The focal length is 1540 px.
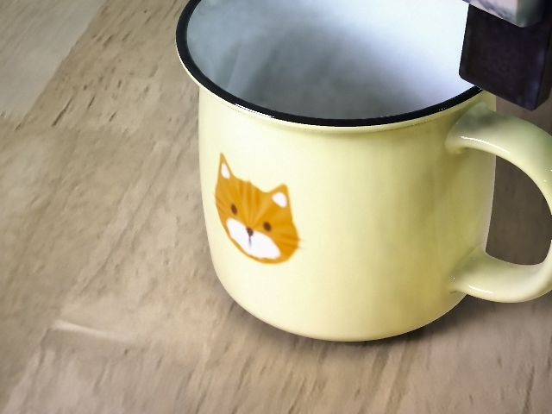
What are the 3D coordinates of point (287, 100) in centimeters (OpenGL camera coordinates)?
(0.4, 3.4, -49.2)

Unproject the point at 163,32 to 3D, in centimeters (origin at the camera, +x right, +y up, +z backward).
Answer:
(-4.4, 6.8, -59.7)

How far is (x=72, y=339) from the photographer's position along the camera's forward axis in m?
0.462

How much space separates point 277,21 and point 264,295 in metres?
0.086

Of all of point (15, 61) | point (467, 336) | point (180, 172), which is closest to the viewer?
point (467, 336)

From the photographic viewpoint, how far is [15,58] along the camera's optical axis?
586 mm

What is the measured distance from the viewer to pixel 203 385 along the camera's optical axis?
445 mm

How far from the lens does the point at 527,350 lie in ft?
1.482

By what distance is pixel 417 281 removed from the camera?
438 millimetres

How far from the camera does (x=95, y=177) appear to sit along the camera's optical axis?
1.723ft

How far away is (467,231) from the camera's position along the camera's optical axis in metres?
0.441

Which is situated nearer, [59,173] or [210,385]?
[210,385]

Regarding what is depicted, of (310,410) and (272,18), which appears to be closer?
(310,410)

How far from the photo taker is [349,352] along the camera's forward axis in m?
0.454

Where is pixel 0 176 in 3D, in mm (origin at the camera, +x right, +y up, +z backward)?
(-94, 10, -527)

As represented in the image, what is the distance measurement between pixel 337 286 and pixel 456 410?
4.8 cm

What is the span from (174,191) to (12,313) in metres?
0.075

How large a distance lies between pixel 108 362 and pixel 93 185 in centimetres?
8.7

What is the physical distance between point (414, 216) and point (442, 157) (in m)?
0.018

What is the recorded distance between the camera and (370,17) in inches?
18.74

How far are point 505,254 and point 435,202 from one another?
7.0cm

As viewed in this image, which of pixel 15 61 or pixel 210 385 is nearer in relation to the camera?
pixel 210 385

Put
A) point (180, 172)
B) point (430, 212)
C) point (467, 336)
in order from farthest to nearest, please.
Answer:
point (180, 172), point (467, 336), point (430, 212)
